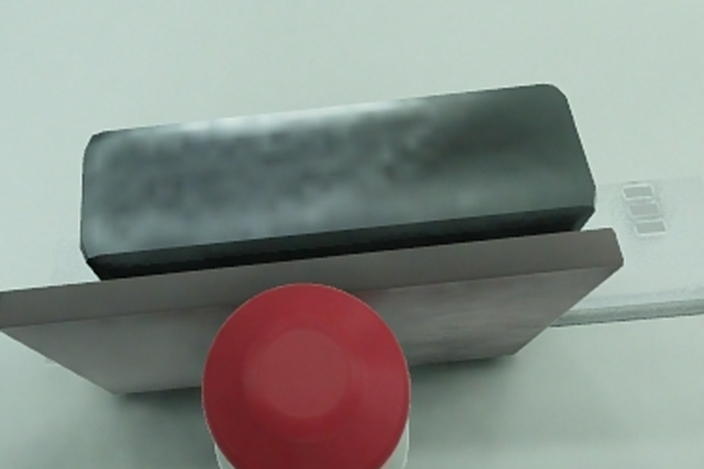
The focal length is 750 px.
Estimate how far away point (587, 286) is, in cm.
22.0
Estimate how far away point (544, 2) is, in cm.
40.7
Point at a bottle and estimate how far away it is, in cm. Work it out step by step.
Position in the image: (281, 421)
Edges: (203, 404), (410, 404)
Span in pixels = 410 − 203 = 207 px
True span ≈ 4.6 cm
Distance = focal length × true span ÷ span in pixels = 750 × 4.6 ÷ 207 = 16.7 cm
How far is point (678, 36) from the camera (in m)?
0.390
